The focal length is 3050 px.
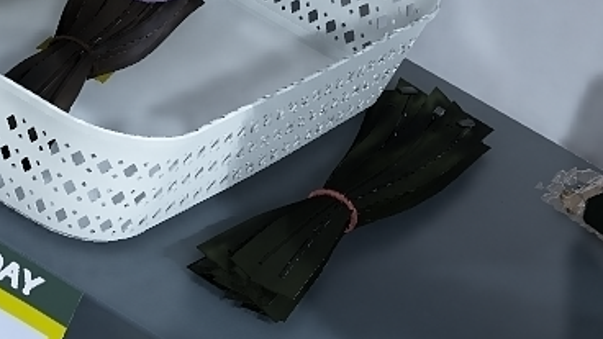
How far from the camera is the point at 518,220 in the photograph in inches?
61.29

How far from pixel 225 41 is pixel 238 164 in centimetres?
16.5

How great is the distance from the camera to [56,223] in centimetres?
138.5

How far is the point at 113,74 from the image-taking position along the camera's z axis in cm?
154.2

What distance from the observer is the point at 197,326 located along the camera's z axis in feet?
4.474

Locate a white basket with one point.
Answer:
(141, 151)

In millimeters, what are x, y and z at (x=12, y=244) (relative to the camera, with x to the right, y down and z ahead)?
(-130, 34, 1372)

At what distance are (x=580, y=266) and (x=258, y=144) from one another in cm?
18.5

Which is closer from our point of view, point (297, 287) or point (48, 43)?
point (297, 287)

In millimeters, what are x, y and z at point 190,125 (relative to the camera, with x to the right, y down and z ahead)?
(-55, -22, 1522)

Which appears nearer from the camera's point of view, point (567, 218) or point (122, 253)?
point (122, 253)

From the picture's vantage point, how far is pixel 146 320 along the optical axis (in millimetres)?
1354

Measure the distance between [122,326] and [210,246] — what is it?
6.7cm

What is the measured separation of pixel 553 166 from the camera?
5.329 ft

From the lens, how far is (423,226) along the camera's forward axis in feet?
4.975

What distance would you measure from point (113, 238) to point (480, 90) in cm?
34.4

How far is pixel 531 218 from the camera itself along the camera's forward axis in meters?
1.563
